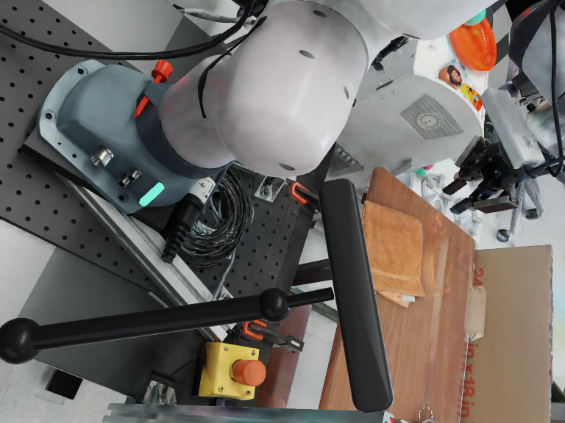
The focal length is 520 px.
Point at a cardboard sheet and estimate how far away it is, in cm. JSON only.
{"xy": [504, 334], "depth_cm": 109.3}
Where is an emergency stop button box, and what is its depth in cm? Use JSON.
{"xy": [235, 369], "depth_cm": 73.7}
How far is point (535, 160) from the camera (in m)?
0.684
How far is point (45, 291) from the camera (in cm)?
67.3
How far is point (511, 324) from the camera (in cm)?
109.3
